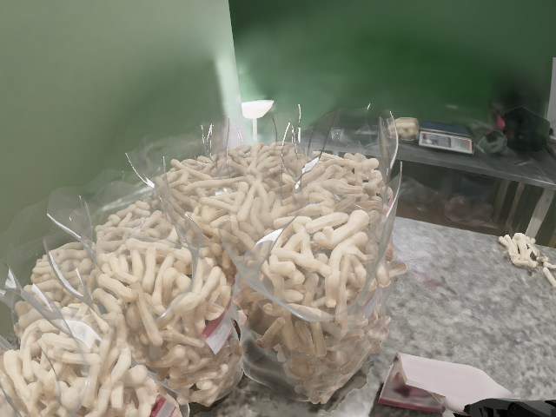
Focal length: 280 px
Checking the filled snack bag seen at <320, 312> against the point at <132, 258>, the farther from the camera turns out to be the point at <132, 258>.
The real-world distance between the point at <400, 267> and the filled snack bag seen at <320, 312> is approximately 16.0 cm.
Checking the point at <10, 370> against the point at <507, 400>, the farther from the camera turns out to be the point at <10, 370>.
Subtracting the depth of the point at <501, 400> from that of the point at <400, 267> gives 19.2 cm.
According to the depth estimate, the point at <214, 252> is 34.5 cm from the camera.
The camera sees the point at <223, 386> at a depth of 32.5 cm.
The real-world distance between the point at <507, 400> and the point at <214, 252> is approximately 33.1 cm.
